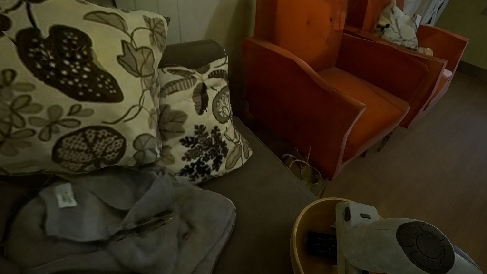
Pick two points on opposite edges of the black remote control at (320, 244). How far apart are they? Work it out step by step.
Actual span ~ 5.8 cm
Edges: (319, 256), (322, 233)
Span in pixels = sqrt((322 - 319)**2 + (256 - 233)**2) = 23 px
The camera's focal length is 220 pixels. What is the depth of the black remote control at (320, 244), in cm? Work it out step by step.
Distance from the camera = focal length * actual span / span in pixels = 220 * 5.8 / 23 = 55.5 cm
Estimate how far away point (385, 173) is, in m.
1.421
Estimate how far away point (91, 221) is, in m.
0.428
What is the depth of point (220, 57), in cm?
81.0
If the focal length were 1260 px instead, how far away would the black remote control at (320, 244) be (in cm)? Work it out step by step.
Distance from the camera = focal length * actual span / span in pixels = 1260 * 5.8 / 23 = 317.7 cm
